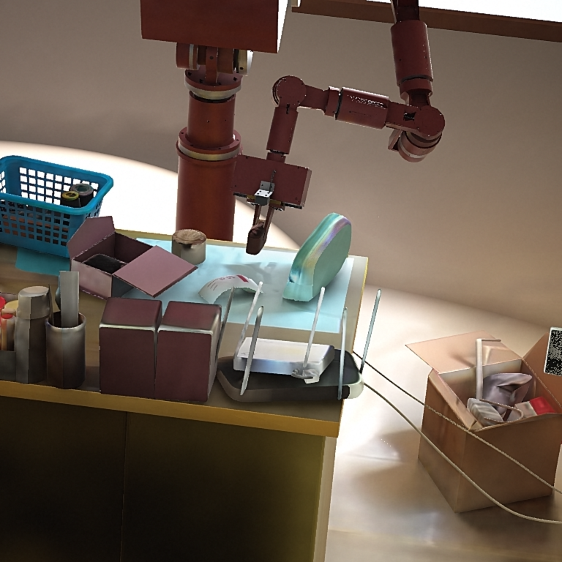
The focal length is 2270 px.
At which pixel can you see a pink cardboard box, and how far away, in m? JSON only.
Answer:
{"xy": [96, 231], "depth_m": 4.339}

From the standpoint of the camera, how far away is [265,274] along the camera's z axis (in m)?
4.40

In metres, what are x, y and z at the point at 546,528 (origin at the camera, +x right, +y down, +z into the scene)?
(0.586, 0.547, 5.013)

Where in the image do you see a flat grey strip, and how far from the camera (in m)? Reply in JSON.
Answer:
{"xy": [72, 290], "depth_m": 3.917}

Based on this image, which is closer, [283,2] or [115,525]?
[115,525]

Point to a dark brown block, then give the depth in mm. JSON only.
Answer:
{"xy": [258, 231], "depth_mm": 4357}

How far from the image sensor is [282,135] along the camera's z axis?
4.37 metres

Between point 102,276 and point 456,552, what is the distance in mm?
1138

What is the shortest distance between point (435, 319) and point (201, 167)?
43.52 inches

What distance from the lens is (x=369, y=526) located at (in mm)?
4971

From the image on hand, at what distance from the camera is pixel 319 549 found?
439.4cm

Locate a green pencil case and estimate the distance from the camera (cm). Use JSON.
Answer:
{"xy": [326, 244], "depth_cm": 428.9}

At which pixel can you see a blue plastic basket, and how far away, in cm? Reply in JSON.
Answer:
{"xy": [46, 167], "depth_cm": 446.9}

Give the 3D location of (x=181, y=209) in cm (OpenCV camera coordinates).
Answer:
(-21.7, -15.6, 496.6)

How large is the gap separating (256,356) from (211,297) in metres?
0.32

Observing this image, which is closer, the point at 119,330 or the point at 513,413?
the point at 119,330

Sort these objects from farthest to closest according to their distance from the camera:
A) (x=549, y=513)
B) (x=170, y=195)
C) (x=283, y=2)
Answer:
(x=170, y=195), (x=549, y=513), (x=283, y=2)

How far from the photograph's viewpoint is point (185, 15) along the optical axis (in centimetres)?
463.9

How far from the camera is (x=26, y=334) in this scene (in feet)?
12.95

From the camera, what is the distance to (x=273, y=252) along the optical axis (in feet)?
14.71

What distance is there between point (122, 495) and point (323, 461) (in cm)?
37.5

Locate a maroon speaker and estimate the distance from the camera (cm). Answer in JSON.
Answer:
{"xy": [182, 364], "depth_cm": 394.6}

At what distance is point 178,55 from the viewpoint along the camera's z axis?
15.677ft
